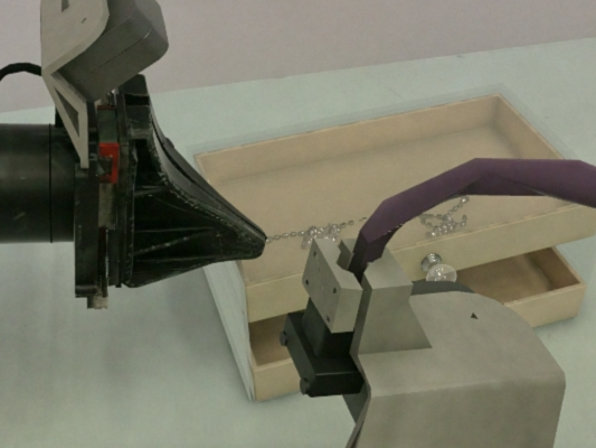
From where this photo was taken, how far away is the beige container at column 541, row 229?
=> 49.0cm.
Is the surface at column 492, row 263 less than 30cm away from where the picture was taken? Answer yes or no.
=> No.
Roughly how far is the beige container at column 541, row 229 from the surface at column 106, row 262 in the actual scene?
=> 25.6cm.
